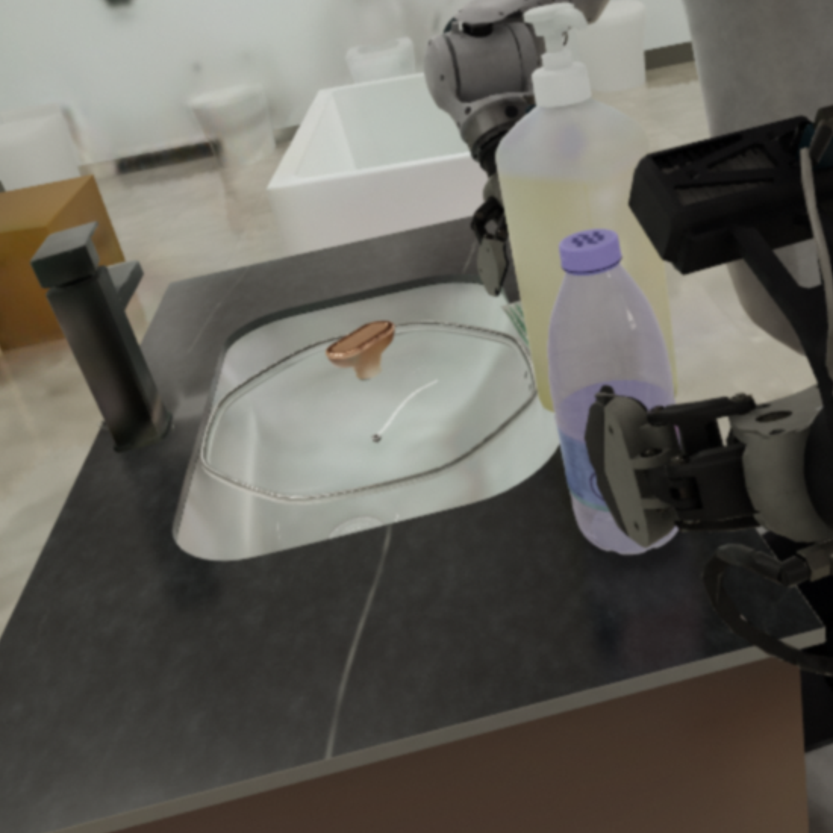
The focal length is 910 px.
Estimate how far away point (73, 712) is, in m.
0.52
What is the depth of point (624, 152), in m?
0.60
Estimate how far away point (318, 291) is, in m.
1.05
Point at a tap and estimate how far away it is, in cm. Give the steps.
Position in the image: (77, 261)
Edge pixels: (31, 266), (95, 247)
Apparent span = sqrt((95 - 31)**2 + (266 - 247)**2) = 67 px
Actual span ~ 5.1 cm
Depth = focal length * actual span / apparent span = 910 * 5.1 / 67 = 69.3 cm
